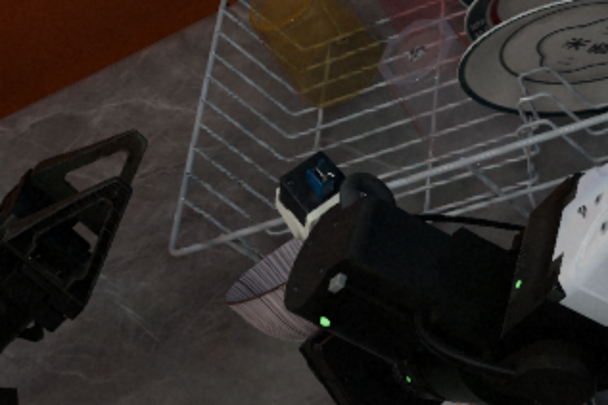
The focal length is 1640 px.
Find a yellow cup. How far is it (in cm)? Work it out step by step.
Pixel: (290, 27)
Edge pixels: (281, 70), (348, 3)
Span in pixels = sqrt((348 - 281)^2 + (70 - 3)^2) = 95 px
Physical span: about 7.7 cm
Distance = focal length * physical span / span in pixels = 1640 * 7.7 / 95 = 132.9 cm
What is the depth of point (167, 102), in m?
1.527
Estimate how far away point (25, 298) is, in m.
0.969
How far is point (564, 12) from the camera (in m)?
1.071
